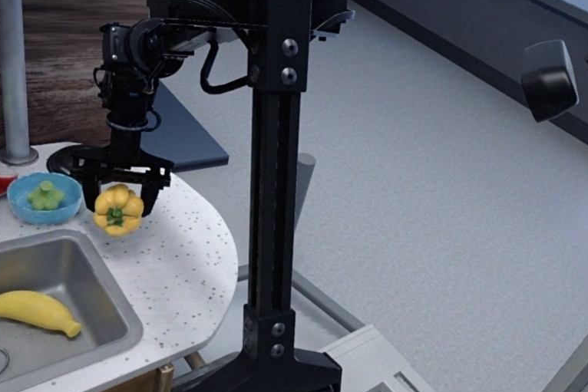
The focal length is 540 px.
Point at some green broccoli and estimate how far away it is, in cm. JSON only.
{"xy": [44, 196], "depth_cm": 61.5}
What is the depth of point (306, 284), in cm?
130.5
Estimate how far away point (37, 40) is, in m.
0.655
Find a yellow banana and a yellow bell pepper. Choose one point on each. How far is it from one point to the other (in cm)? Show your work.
Yellow banana: pixel (8, 302), depth ≈ 57.2 cm
Yellow bell pepper: pixel (126, 215), depth ≈ 57.1 cm
Difference across the image ≈ 15.5 cm
Depth difference = 57.2 − 57.1 = 0.1 cm
Straight-line distance = √(difference across the image² + depth difference²) = √(15.5² + 0.1²) = 15.5 cm
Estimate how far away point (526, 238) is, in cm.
200.3
